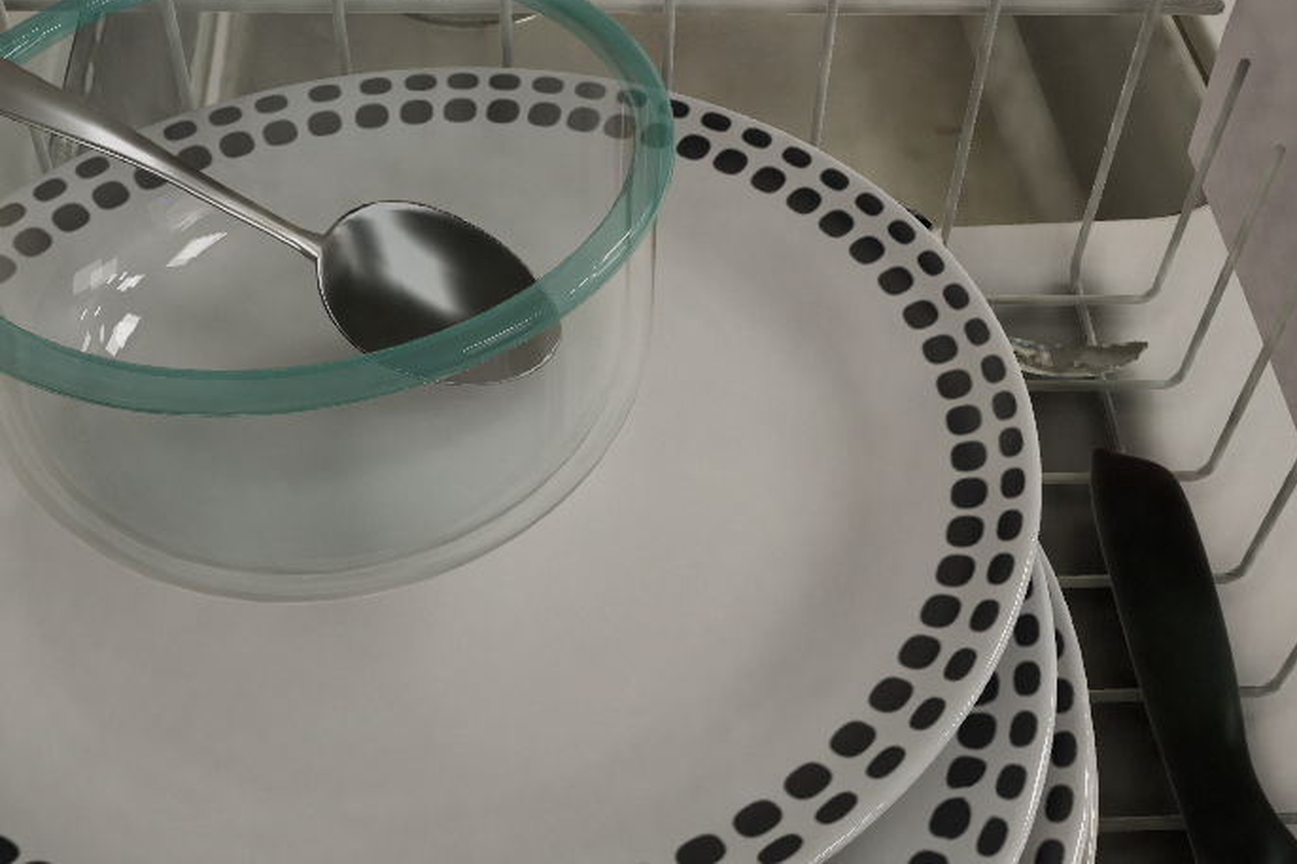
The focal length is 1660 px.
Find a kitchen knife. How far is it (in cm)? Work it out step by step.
Location: (1163, 624)
Edge pixels: (1138, 680), (1230, 648)
Span in pixels = √((1230 - 1138)² + (680 - 648)²) = 97 px
True span ≈ 2.5 cm
Distance = focal length × true span / span in pixels = 1660 × 2.5 / 97 = 42.8 cm
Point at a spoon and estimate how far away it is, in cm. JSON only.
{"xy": [367, 292], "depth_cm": 37.0}
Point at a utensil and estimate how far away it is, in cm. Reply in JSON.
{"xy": [1037, 360], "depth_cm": 48.5}
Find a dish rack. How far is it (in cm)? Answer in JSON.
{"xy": [1292, 129], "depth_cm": 44.9}
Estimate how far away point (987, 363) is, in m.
0.37
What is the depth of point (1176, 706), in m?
0.41
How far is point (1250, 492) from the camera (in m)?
0.48
